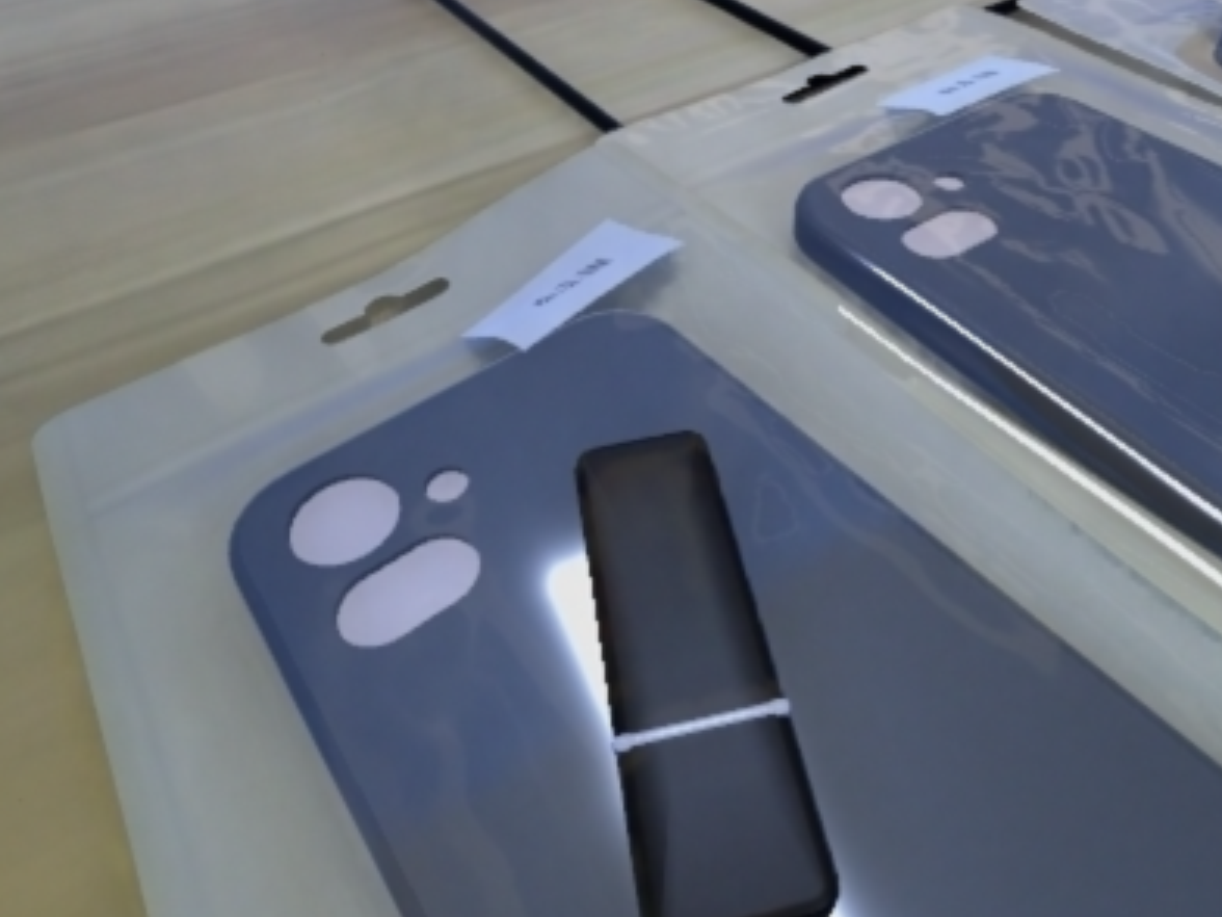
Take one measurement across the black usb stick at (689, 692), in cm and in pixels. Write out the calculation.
Physical size: about 1.8 cm
Endpoints: (607, 713), (778, 670)
Size in pixels = sqrt((778 - 607)^2 + (713 - 670)^2) = 176 px
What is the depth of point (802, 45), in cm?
20.6
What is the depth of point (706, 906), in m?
0.066
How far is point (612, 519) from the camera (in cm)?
9.2
